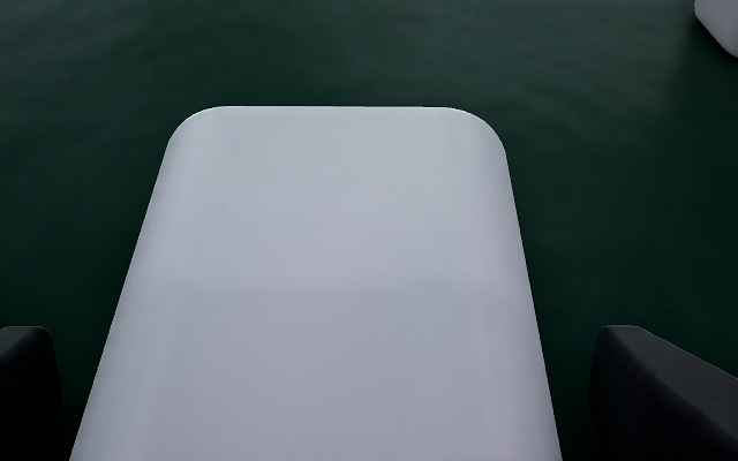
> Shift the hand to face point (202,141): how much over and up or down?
left 1.5 cm, then up 2.3 cm
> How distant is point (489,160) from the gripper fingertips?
about 3.1 cm
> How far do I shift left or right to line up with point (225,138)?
left 1.2 cm
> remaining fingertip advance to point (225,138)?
about 1.3 cm
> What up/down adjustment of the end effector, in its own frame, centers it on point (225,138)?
up 2.3 cm
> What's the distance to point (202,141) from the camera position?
about 8.3 cm
